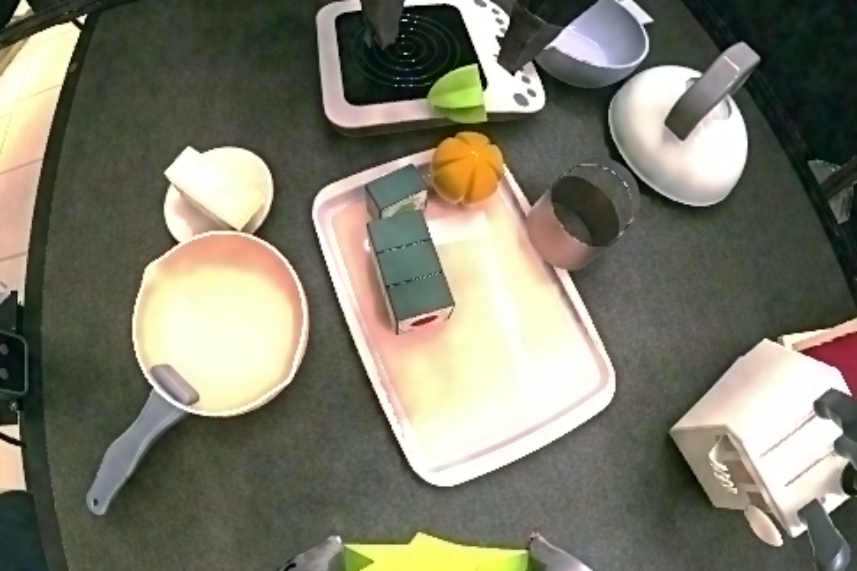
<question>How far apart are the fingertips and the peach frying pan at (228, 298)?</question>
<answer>Around 0.235 metres to the peach frying pan at (228, 298).</answer>
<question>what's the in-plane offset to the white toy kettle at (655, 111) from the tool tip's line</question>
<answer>0.171 metres to the right and 0.125 metres up should do it.</answer>
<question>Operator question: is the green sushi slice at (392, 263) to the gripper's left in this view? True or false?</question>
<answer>true</answer>
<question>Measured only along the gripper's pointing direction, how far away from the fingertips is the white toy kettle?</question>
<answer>About 0.260 metres.</answer>
